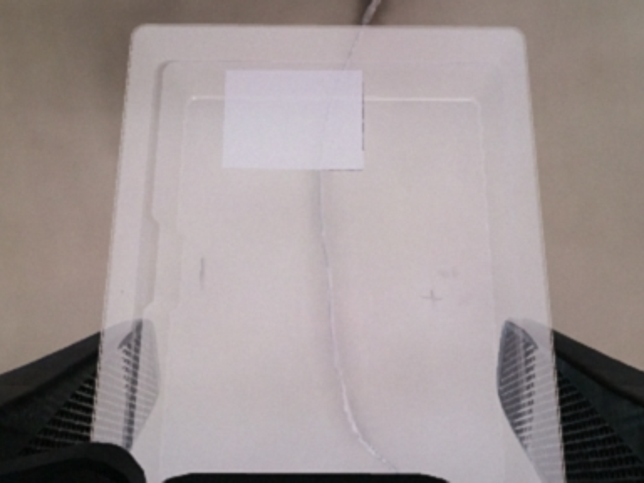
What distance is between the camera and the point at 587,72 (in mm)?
219

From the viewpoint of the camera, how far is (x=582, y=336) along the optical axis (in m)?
0.201

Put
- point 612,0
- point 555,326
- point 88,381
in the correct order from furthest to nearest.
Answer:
point 612,0
point 555,326
point 88,381

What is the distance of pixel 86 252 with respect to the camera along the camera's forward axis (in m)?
0.214

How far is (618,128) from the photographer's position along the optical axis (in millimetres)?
215

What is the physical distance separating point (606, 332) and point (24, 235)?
0.270m

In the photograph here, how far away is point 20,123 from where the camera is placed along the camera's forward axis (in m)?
0.224

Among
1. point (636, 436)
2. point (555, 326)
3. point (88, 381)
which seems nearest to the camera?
point (636, 436)

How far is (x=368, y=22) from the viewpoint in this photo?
22.1cm

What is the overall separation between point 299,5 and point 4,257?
0.606 feet

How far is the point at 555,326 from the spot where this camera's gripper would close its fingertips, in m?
0.133

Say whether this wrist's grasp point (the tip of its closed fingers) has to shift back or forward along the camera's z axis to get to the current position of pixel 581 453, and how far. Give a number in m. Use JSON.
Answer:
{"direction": "back", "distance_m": 0.038}

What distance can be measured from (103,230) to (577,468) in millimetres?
204

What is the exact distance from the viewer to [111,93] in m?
0.224

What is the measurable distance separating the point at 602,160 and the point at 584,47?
0.058 meters

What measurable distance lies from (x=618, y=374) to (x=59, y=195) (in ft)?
0.749

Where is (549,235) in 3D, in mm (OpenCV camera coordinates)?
(106, -3, 208)

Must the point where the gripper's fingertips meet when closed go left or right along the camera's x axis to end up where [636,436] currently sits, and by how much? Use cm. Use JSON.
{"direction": "right", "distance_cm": 4.5}

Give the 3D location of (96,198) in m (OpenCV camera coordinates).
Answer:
(-0.106, -0.020, 0.217)

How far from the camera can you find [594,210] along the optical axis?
0.209 meters

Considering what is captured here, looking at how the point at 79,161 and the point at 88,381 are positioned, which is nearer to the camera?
the point at 88,381

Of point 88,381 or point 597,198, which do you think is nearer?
point 88,381

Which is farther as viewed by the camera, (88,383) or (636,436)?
(88,383)

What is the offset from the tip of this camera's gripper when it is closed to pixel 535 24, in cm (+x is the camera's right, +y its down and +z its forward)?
(10.4, -13.7, 10.4)

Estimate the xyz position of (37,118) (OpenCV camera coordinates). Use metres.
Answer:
(-0.137, -0.059, 0.224)

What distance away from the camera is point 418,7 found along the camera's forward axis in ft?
0.743

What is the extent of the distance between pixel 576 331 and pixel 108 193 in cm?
22.5
